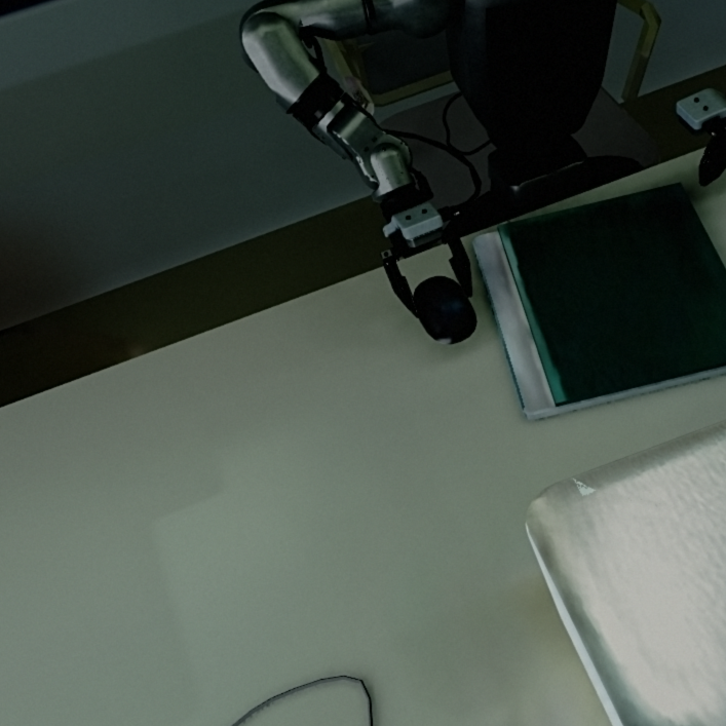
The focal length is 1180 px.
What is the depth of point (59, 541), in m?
1.328
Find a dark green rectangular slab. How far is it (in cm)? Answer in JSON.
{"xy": [577, 278], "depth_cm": 147.6}
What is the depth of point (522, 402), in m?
1.360
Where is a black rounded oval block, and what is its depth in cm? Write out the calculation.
Location: (442, 318)
Opposite edges: (420, 322), (468, 298)
Apparent size = √((468 - 420)² + (322 - 298)²) = 54 px
Real size ≈ 6.5 cm
Distance = focal length · real size / apparent size = 1180 · 6.5 / 54 = 142.0 cm
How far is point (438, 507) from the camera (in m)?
1.291
